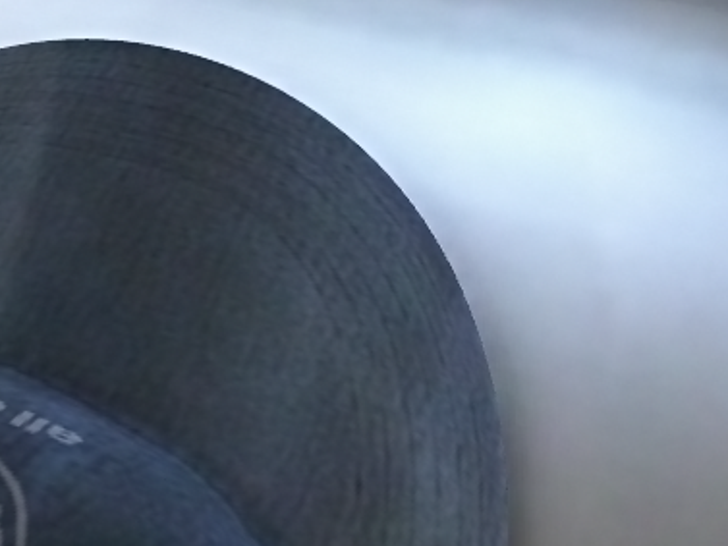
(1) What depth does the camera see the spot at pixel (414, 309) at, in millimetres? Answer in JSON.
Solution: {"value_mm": 238}
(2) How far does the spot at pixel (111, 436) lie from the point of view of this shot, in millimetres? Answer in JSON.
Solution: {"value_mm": 186}
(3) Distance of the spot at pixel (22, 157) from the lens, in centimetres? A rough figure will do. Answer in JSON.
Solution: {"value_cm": 23}
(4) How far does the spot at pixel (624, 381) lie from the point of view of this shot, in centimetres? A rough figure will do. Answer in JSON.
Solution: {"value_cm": 26}
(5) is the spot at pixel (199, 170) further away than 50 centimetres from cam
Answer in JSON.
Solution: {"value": false}
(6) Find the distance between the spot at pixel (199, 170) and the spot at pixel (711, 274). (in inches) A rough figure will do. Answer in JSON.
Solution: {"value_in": 4}
